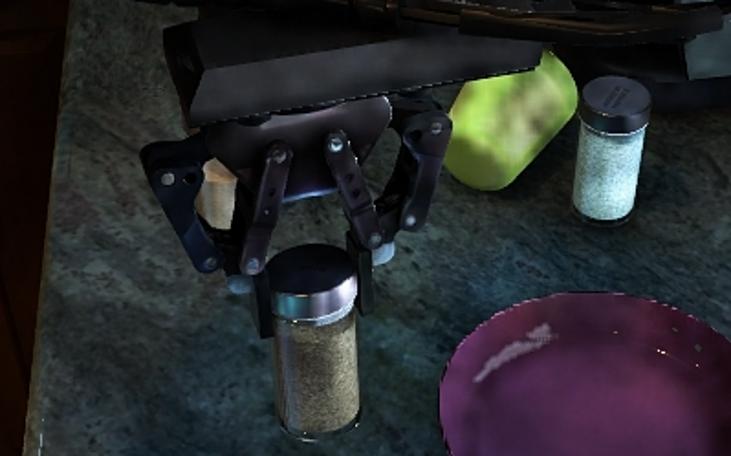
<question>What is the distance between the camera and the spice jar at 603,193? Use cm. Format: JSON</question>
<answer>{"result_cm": 85.7}</answer>
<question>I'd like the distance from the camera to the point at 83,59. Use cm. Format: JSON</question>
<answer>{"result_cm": 103.6}</answer>
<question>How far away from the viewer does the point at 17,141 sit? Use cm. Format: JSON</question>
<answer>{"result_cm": 137.1}</answer>
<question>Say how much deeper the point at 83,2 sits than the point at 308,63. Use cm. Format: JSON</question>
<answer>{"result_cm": 62.5}</answer>
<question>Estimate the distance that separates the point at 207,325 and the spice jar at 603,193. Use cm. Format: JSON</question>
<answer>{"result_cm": 26.4}</answer>
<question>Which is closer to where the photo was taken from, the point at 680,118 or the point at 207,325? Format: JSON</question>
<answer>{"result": "point at 207,325"}</answer>
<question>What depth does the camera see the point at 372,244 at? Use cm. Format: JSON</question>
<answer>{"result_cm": 62.1}</answer>
